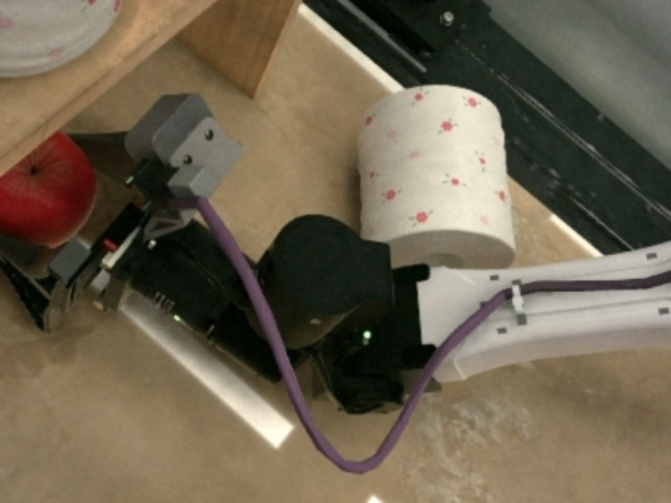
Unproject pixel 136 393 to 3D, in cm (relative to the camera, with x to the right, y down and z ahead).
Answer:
(-13.0, 9.3, 49.0)

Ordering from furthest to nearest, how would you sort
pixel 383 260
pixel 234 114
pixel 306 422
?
pixel 234 114, pixel 383 260, pixel 306 422

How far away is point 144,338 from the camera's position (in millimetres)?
507

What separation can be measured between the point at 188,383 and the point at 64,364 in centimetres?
8.1

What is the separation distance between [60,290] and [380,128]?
10.44 inches

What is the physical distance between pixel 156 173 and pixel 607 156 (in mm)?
497

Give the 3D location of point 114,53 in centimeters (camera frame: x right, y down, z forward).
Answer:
(-9.9, -8.9, 33.6)

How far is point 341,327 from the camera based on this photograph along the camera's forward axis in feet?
1.398

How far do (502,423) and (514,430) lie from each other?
0.011 metres

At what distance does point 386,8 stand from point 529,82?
157mm

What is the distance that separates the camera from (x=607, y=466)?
59.2 centimetres

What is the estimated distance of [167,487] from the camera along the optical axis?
473 mm

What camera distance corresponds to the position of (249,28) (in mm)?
562

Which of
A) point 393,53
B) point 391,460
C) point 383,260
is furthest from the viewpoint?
point 393,53

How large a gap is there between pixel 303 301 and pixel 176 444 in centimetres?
17.2

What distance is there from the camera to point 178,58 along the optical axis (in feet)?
2.006

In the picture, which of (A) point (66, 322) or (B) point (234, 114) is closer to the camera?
(A) point (66, 322)

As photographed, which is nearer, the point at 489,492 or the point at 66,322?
the point at 66,322

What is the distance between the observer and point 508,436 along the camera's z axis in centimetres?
57.3

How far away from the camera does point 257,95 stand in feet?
2.037

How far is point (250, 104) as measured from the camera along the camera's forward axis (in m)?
0.617

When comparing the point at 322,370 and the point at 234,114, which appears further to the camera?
the point at 234,114

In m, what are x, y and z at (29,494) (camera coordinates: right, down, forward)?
(-0.182, 0.145, 0.444)
